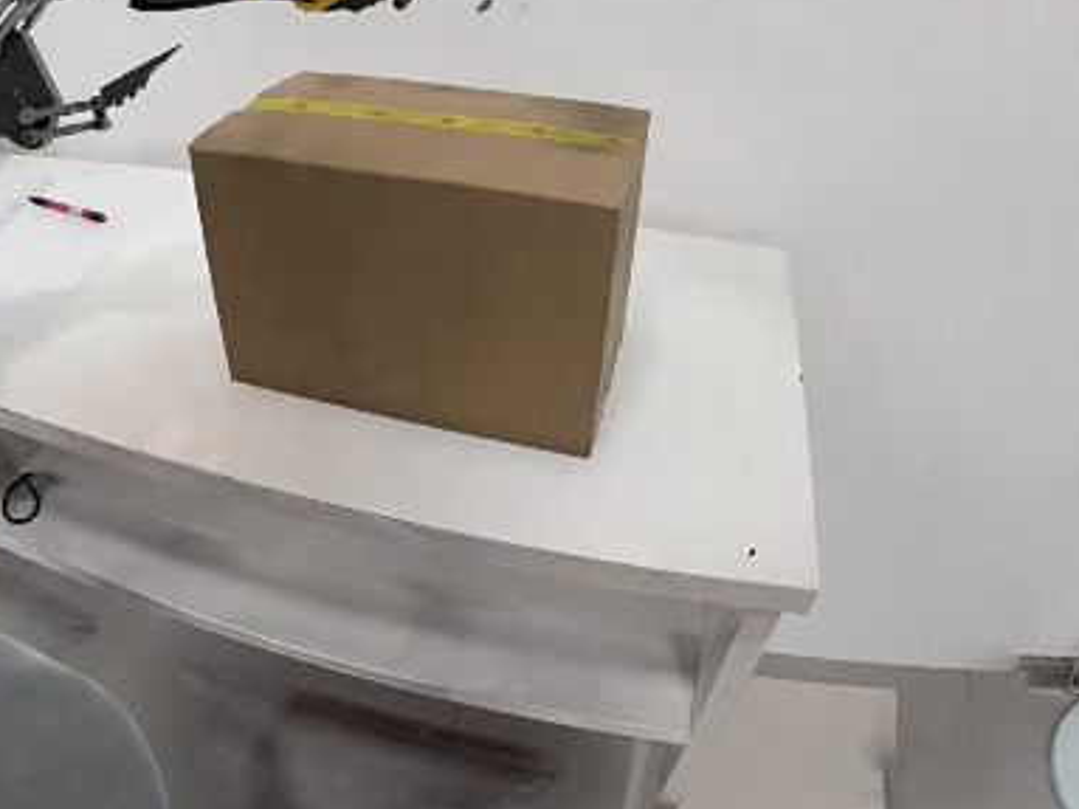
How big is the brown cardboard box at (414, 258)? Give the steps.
Actual size ≈ 26.9 cm
Endpoints: (203, 232), (630, 285)
Apparent size = √((630 - 203)² + (285 - 232)²) = 430 px
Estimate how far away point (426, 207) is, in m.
0.432
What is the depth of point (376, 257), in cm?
45.9
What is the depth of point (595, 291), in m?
0.433
